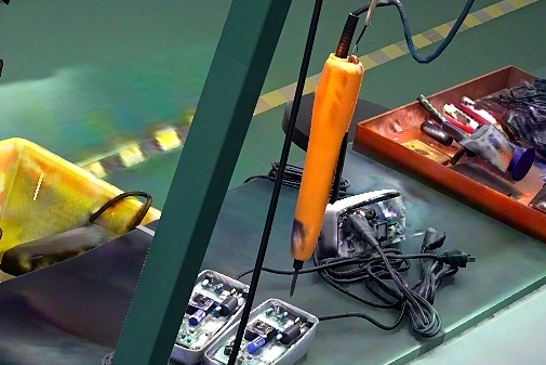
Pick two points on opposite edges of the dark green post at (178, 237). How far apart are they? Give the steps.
True size ≈ 5.4 cm
Opposite edges: (155, 230), (207, 247)
Size in the image = √((207 - 155)² + (247 - 230)²) = 55 px
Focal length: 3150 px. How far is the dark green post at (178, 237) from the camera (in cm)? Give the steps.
Depth = focal length · true size / size in the image = 3150 · 5.4 / 55 = 309.3 cm
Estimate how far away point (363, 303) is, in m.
3.888
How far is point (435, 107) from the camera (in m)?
4.545
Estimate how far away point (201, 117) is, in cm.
299.5
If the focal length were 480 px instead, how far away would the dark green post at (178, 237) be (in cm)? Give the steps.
Depth = focal length · true size / size in the image = 480 · 5.4 / 55 = 47.1 cm
